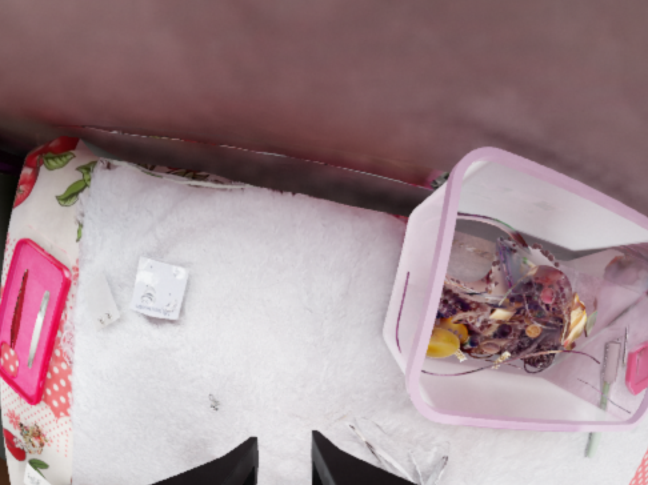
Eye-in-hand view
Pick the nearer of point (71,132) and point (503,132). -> point (503,132)
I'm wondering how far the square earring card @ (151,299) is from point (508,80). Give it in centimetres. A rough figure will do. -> 24 cm
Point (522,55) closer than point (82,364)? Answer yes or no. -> yes
